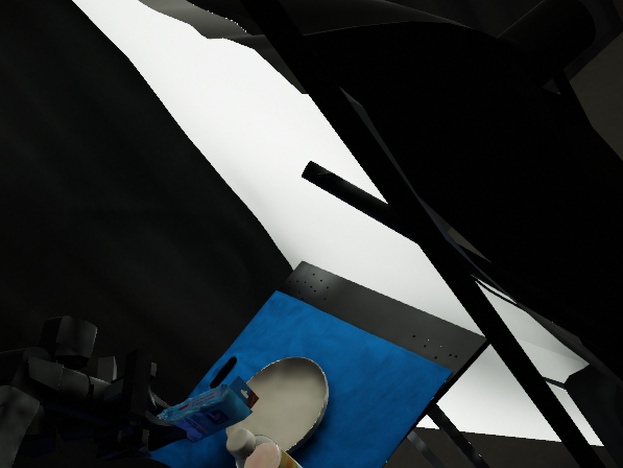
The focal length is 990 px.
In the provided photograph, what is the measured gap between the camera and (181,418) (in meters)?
1.606

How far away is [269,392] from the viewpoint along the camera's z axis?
1.699 m

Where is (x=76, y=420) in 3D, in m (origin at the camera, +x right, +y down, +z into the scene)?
(-0.376, 0.299, 1.581)

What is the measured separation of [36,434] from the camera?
156.1cm

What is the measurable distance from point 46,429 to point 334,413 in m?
0.463

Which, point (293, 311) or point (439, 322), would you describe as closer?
point (439, 322)

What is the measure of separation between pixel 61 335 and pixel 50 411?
11.13 inches

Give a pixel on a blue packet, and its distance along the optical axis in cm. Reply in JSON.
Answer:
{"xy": [214, 415], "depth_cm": 160.9}

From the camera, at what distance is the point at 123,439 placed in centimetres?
136.9

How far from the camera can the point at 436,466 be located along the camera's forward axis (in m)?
2.048

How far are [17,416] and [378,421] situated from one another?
1.826 feet

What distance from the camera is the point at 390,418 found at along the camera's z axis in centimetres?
151.4

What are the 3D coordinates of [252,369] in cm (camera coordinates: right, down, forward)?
(-10.7, 24.2, 176.7)

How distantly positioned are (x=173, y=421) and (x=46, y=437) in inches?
7.92

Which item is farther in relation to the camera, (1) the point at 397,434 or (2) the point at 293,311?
(2) the point at 293,311

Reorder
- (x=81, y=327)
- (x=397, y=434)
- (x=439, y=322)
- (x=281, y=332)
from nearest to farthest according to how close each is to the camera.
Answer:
1. (x=81, y=327)
2. (x=397, y=434)
3. (x=439, y=322)
4. (x=281, y=332)

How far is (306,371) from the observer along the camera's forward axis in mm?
1675

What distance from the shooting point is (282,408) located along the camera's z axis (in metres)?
1.655
